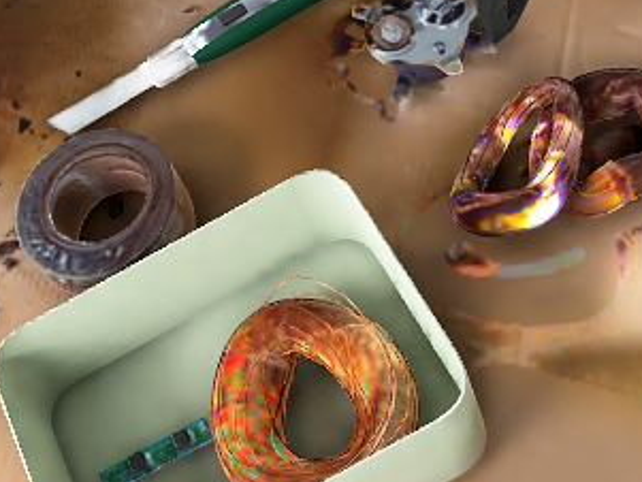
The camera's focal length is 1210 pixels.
Which object has the greater depth, the green handled knife near (x=239, y=18) or the orange copper wire coil near (x=242, y=402)? Answer: green handled knife
Which object has the greater depth, the small metal component near (x=438, y=28) or point (x=342, y=327)? Answer: small metal component near (x=438, y=28)
Which object has the greater depth, point (x=331, y=15) or point (x=82, y=468)? Answer: point (x=331, y=15)
Which object has the greater depth, point (x=237, y=429) or the thick grayish-brown ring near (x=88, y=182)? Answer: thick grayish-brown ring near (x=88, y=182)
What's the z-distance of point (x=259, y=126) from the camera, in centimetres? Answer: 64.2
How far from the camera would you say point (x=227, y=256) is, in centimetres? Answer: 56.5
